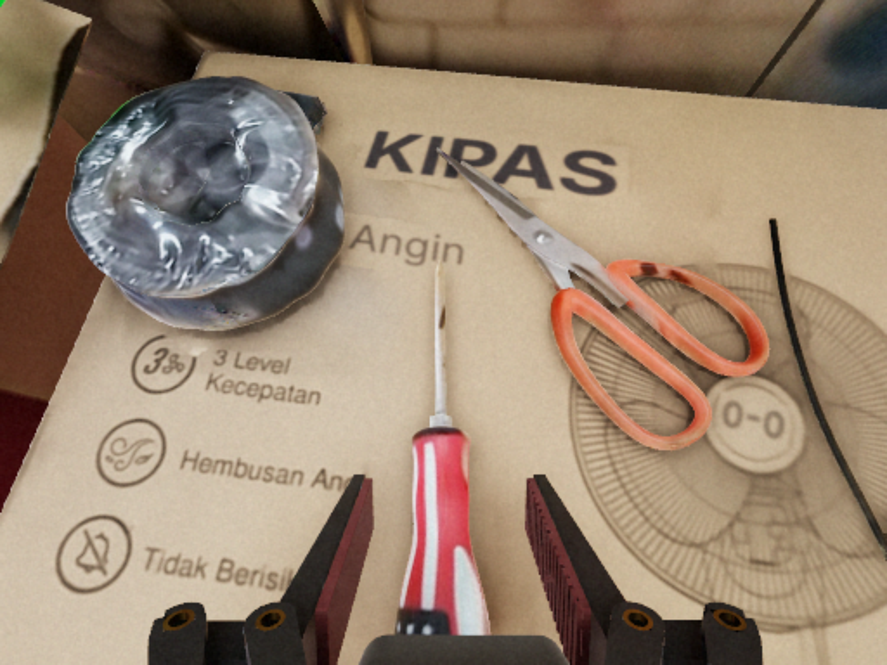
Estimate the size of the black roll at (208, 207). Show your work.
Physical span ≈ 14.6 cm
Endpoints: (141, 93), (271, 316)
Apparent span = √((271 - 141)² + (316 - 93)²) = 258 px
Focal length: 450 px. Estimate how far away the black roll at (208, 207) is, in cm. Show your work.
Depth = focal length × physical span / apparent span = 450 × 14.6 / 258 = 25.5 cm
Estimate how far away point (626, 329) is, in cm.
25.5
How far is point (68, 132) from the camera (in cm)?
40.9
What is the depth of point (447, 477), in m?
0.213
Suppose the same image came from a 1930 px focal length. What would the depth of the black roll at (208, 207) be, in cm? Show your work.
Depth = focal length × physical span / apparent span = 1930 × 14.6 / 258 = 109.2 cm
